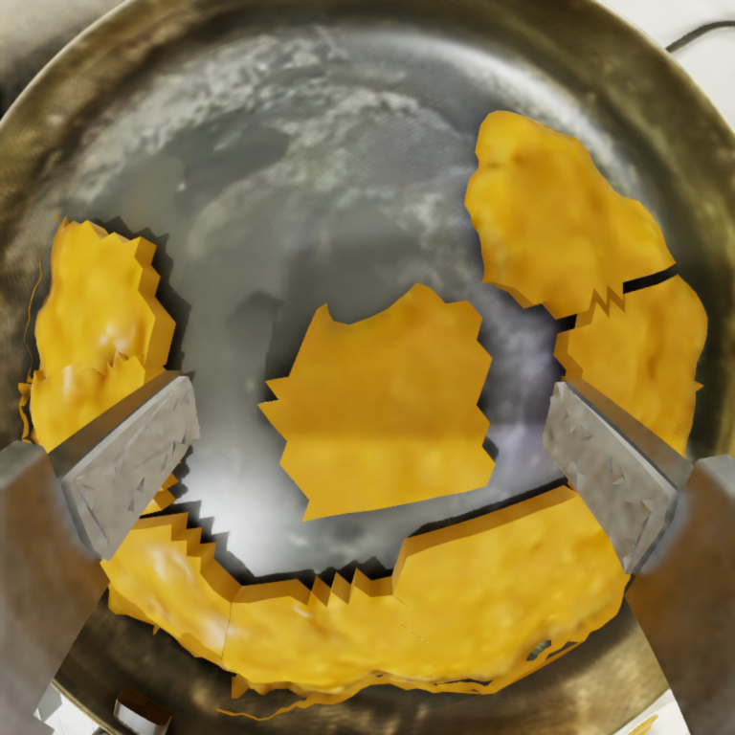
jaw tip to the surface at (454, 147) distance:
9.0 cm
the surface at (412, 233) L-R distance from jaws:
Right 1.1 cm
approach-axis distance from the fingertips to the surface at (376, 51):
7.0 cm
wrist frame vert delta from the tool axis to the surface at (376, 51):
Up 10.6 cm
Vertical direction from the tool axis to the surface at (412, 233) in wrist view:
Up
